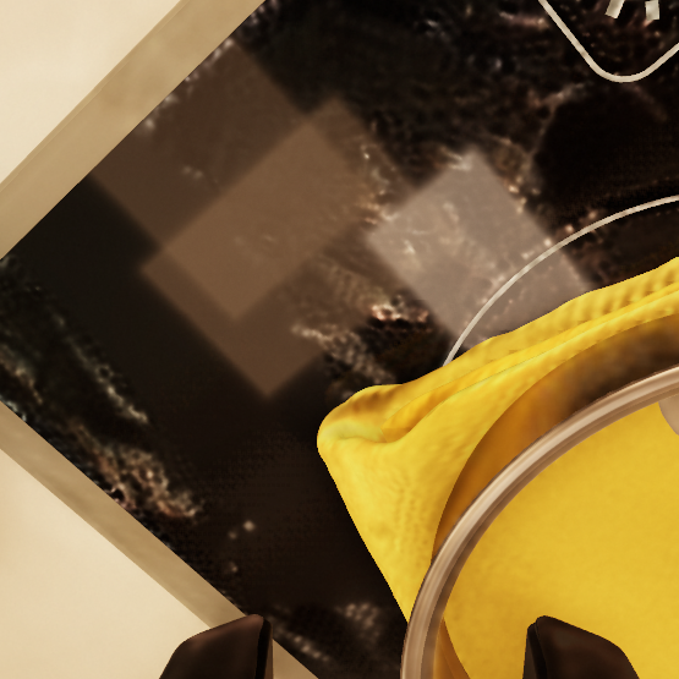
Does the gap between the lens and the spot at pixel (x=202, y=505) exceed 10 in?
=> No
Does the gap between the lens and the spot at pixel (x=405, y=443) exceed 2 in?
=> Yes
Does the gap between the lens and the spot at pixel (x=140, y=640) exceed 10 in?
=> No
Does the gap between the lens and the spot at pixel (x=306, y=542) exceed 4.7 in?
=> Yes
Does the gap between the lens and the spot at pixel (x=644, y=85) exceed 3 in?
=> Yes
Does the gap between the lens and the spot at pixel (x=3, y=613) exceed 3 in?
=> Yes
